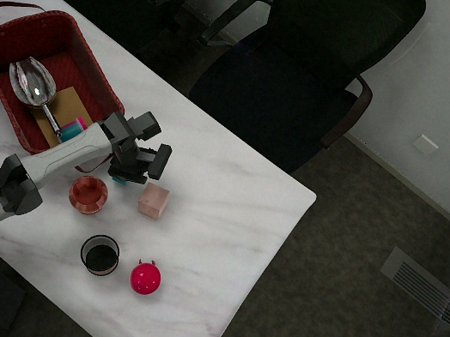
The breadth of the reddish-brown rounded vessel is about 0.09m.
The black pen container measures 0.10m across.
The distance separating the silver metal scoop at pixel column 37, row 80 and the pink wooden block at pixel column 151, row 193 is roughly 0.47m.
